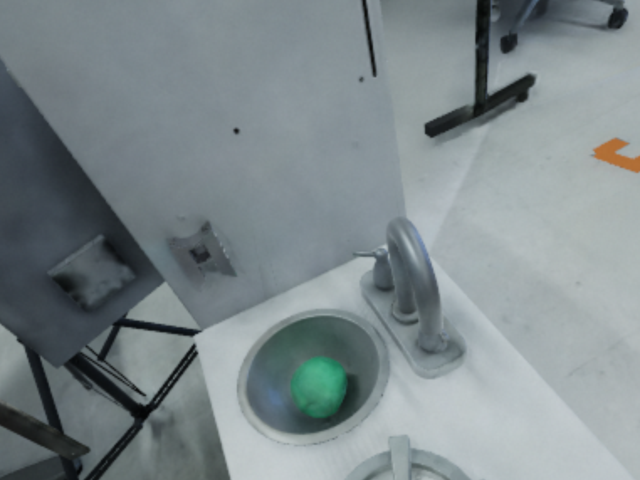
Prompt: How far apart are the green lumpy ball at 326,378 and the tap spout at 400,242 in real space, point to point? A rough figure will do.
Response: 20 cm

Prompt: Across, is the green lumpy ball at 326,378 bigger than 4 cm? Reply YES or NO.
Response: YES

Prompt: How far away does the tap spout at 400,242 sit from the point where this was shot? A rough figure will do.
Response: 35 cm

